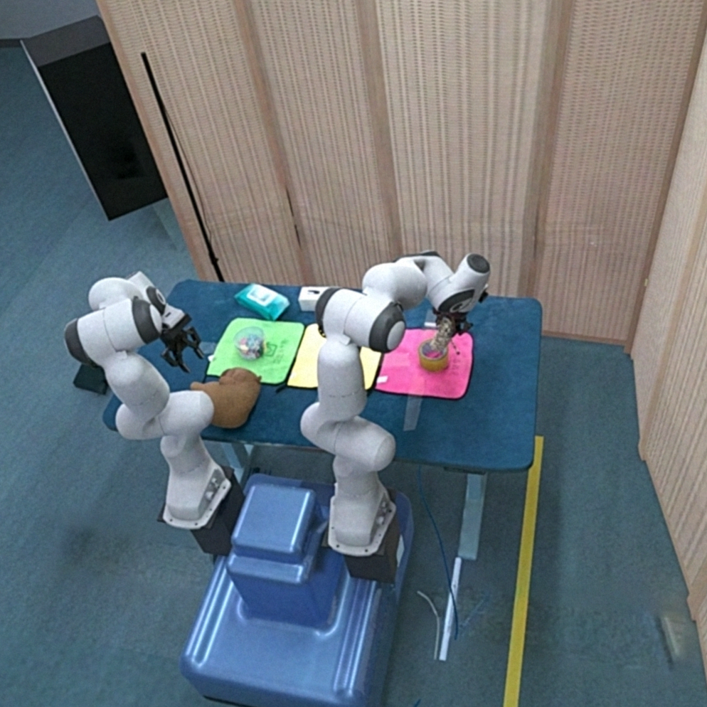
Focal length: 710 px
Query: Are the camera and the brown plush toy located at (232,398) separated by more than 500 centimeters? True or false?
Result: false
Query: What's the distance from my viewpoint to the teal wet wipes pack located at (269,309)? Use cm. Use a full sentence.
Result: The camera sees the teal wet wipes pack located at (269,309) at a depth of 256 centimeters.
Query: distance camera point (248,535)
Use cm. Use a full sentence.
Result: The camera sees point (248,535) at a depth of 196 centimeters.
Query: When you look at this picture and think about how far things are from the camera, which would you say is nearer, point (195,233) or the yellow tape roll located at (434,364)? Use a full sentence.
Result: Between point (195,233) and the yellow tape roll located at (434,364), the one more in the foreground is the yellow tape roll located at (434,364).
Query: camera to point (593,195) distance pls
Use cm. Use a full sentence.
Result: Point (593,195) appears at a camera distance of 267 centimeters.
